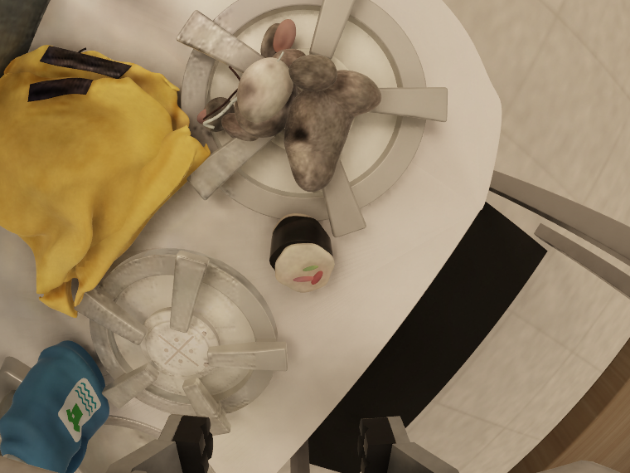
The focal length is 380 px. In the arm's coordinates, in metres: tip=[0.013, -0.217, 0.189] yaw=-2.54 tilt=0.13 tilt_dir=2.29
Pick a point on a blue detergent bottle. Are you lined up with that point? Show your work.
Blue detergent bottle: pixel (76, 401)
Spot straight below the gripper: (287, 297)
Offset right in the image ≈ -0.140 m
Offset up in the image ≈ -0.056 m
Image right, in the arm's axes = (cos(yaw), sin(yaw)) = (cos(-2.54), sin(-2.54)) = (-0.824, -0.566)
Image up, in the arm's axes = (-sin(yaw), cos(yaw)) = (0.566, -0.824)
Move = offset right · image right + offset up · image up = -0.140 · (-0.824, -0.566) + (-0.056) · (0.566, -0.824) = (0.084, 0.125) m
Target = tip + move = (0.013, -0.217) + (0.084, 0.125) = (0.097, -0.092) m
Distance to move = √(0.084² + 0.125²) = 0.151 m
Lined up (within 0.02 m)? 0.151 ≥ 0.02, so no
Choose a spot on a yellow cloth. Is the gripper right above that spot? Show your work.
Yellow cloth: pixel (70, 123)
Spot straight below the gripper: (287, 297)
Offset right in the image ≈ -0.112 m
Offset up in the image ≈ 0.114 m
Image right, in the arm's axes = (cos(yaw), sin(yaw)) = (cos(-2.54), sin(-2.54)) = (-0.824, -0.566)
Image up, in the arm's axes = (-sin(yaw), cos(yaw)) = (0.566, -0.824)
Move = offset right · image right + offset up · image up = -0.112 · (-0.824, -0.566) + 0.114 · (0.566, -0.824) = (0.157, -0.031) m
Target = tip + move = (0.013, -0.217) + (0.157, -0.031) = (0.170, -0.248) m
Distance to move = √(0.157² + (-0.031)²) = 0.160 m
Lined up (within 0.02 m)? 0.160 ≥ 0.02, so no
